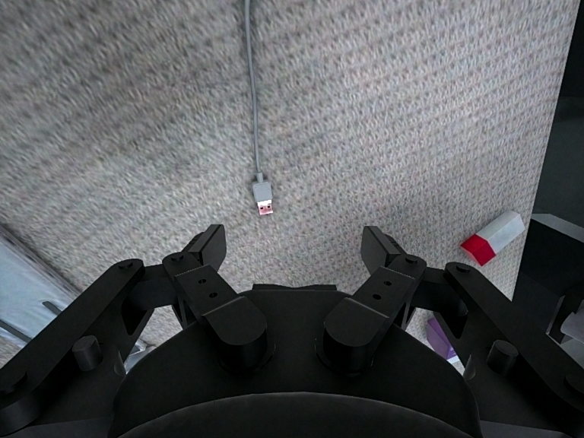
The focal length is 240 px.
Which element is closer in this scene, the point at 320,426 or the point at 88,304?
the point at 320,426

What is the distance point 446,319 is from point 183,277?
10.3 cm

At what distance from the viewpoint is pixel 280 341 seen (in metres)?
0.064

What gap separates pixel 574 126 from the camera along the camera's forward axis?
1.205 ft

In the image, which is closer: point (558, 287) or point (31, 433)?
point (31, 433)

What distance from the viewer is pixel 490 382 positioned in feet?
0.199

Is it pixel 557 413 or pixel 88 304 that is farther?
pixel 88 304

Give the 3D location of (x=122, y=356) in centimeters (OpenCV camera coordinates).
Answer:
(-5.8, 4.7, 8.1)

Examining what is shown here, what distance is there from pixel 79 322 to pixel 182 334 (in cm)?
3.1

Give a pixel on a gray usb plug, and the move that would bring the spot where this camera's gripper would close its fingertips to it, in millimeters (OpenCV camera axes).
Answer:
[265,200], offset (-23, -26, 42)

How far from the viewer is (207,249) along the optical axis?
0.116 meters

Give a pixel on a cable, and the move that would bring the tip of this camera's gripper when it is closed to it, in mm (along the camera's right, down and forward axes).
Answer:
(256, 155), offset (-28, -58, 25)

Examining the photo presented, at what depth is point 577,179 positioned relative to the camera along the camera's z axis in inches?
15.46

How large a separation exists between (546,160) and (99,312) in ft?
2.087

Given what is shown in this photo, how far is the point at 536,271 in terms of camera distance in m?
0.488

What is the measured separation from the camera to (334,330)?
5.7cm

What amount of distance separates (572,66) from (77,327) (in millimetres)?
494

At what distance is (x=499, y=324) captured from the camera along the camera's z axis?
2.72 inches

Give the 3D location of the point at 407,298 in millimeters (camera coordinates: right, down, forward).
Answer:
(40, 27, 81)
